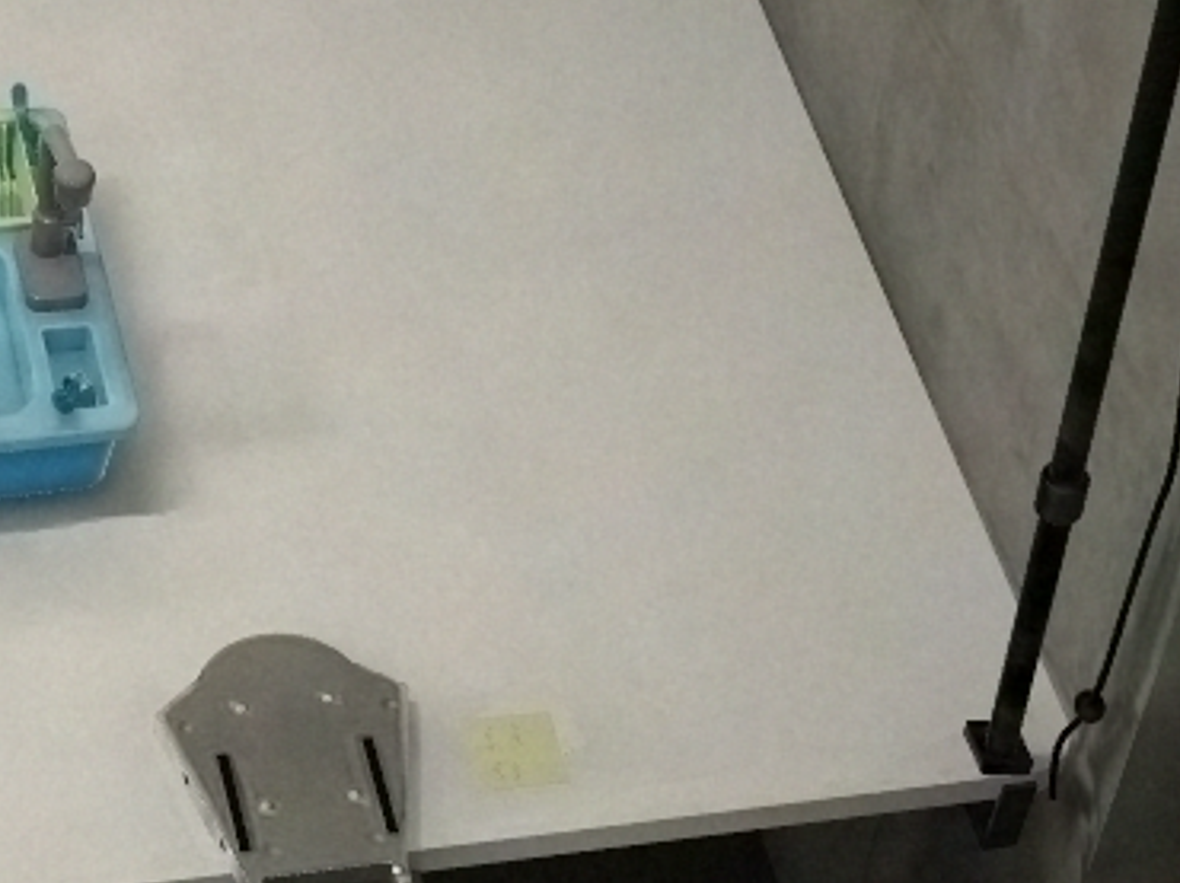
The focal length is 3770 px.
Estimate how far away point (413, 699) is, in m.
2.916
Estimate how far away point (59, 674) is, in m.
2.895
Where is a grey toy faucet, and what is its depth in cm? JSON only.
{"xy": [65, 186], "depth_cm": 286.2}
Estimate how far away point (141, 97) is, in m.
3.384
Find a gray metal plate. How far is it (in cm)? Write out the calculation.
Location: (323, 792)
Opposite edges: (195, 806), (408, 786)
Size in the image = sqrt((408 - 195)^2 + (806 - 786)^2) = 214 px
Actual size ≈ 16.0 cm
Depth = focal length * actual size / size in the image = 3770 * 16.0 / 214 = 281.9 cm
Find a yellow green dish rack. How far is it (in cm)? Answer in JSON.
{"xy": [7, 119], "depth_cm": 318.2}
